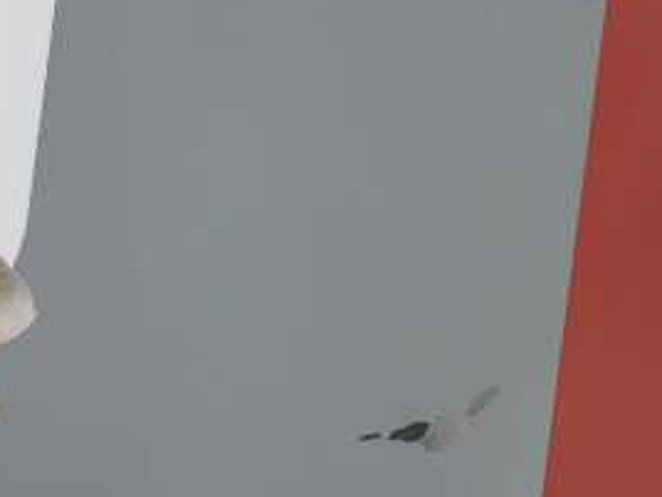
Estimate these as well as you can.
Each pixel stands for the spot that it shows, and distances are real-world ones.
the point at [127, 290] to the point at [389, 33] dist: 1.3 ft
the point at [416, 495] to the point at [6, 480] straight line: 2.0 ft
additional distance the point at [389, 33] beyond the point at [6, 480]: 0.9 ft
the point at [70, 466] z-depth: 5.7 ft
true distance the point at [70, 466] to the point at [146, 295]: 0.5 ft
